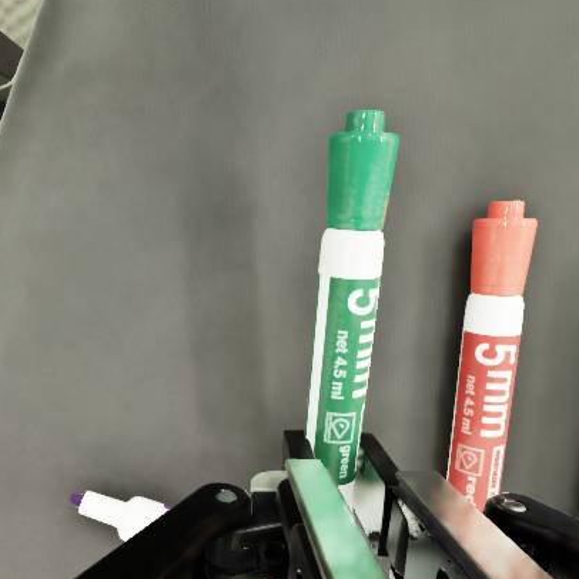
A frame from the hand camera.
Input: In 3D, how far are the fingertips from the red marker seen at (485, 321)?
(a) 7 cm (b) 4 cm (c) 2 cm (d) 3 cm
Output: (a) 7 cm
